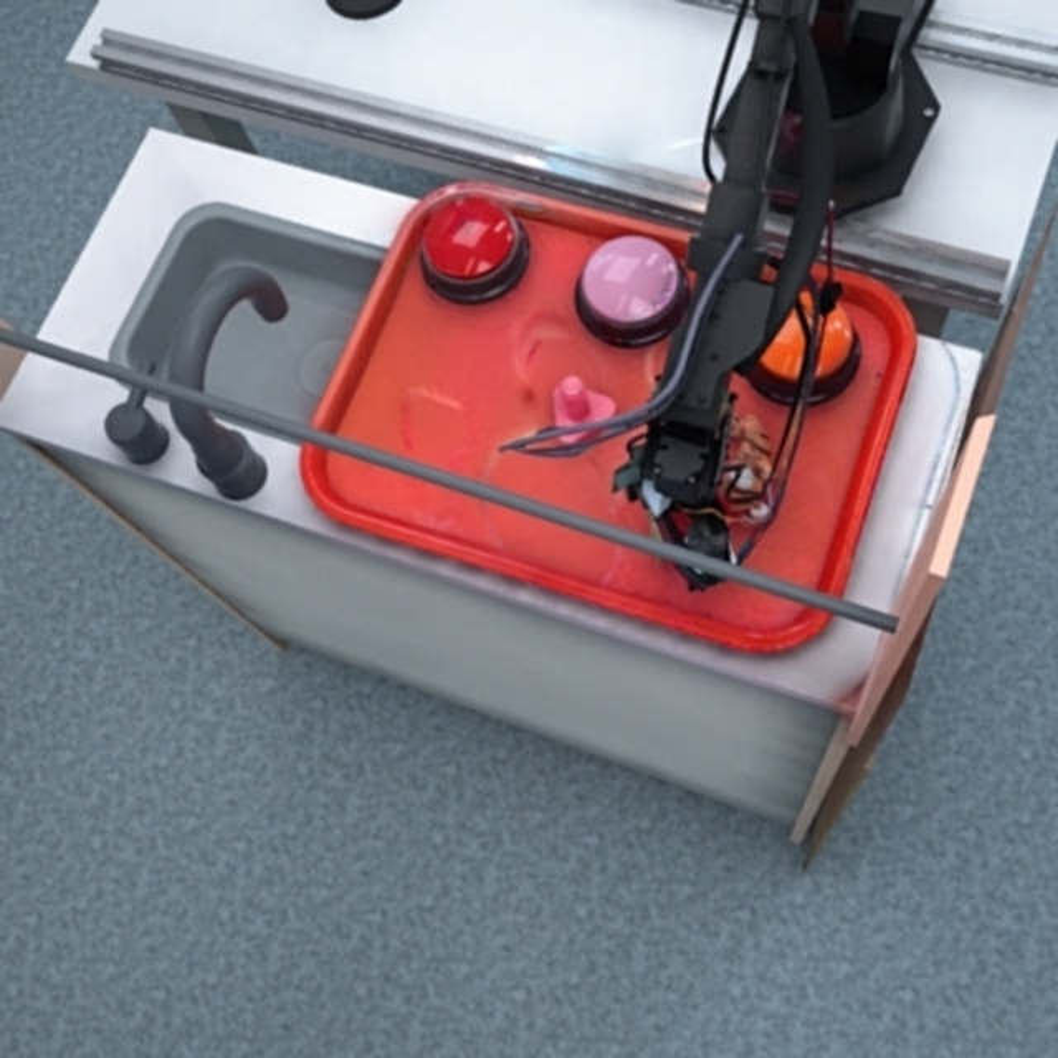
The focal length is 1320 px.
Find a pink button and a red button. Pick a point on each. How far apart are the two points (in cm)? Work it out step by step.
Pink button: at (635, 276), depth ≈ 97.3 cm
Red button: at (471, 250), depth ≈ 100.2 cm
Offset across the image ≈ 12.5 cm
Depth offset = 100.2 − 97.3 = 2.9 cm
Total distance = √(offset across the image² + depth offset²) = √(12.5² + 2.9²) = 12.8 cm
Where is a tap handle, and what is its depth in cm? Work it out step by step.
Position in the image: (146, 432)
Edges: (119, 405), (164, 454)
Span in the image = √((164 − 119)² + (454 − 405)²) = 67 px
Real span ≈ 5.1 cm
Depth = focal length × real span / span in the image = 1320 × 5.1 / 67 = 100.5 cm
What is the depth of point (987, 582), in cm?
165.5
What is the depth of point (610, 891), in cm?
159.0
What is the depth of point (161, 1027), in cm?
160.7
